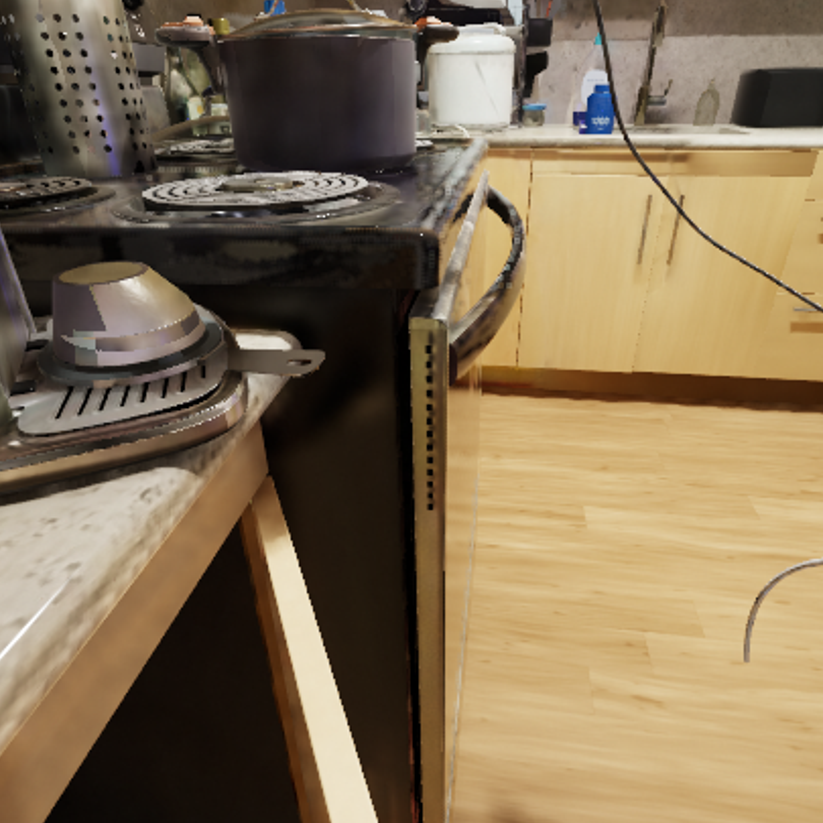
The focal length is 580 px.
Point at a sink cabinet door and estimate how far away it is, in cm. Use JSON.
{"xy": [588, 309], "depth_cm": 188.0}
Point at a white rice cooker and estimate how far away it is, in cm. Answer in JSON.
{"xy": [486, 61], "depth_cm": 166.3}
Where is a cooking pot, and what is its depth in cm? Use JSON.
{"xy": [267, 88], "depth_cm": 60.4}
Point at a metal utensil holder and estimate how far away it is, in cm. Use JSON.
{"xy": [27, 3], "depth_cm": 56.4}
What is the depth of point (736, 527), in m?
1.491
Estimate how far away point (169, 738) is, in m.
0.589
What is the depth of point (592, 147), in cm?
165.8
